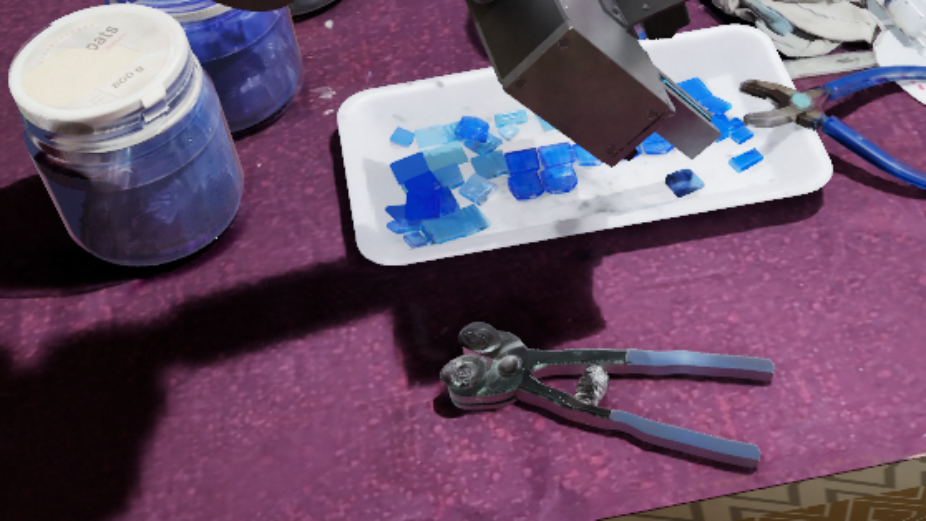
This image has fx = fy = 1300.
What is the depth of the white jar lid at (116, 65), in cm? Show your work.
Real size ≈ 9.8 cm
Edges: (11, 92), (190, 47)
Apparent size = √((190 − 11)² + (92 − 47)²) = 185 px
Depth = focal length × real size ÷ apparent size = 1300 × 9.8 ÷ 185 = 68.9 cm
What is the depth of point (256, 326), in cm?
73.6
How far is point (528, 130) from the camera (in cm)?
82.0
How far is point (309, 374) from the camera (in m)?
0.711
